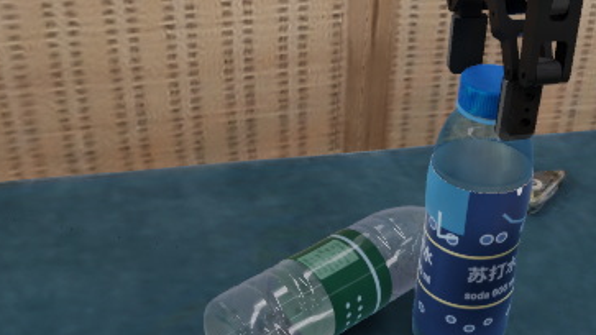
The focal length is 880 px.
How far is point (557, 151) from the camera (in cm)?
86.9
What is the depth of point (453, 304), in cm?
58.6
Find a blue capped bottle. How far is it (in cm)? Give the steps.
Pixel: (455, 302)
Edges: (423, 225), (520, 242)
Size in pixels = √((520 − 423)² + (242 − 225)²) = 98 px
True size ≈ 6.4 cm
Distance = focal length × true size ÷ size in pixels = 880 × 6.4 ÷ 98 = 57.5 cm
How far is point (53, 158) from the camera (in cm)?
109.7
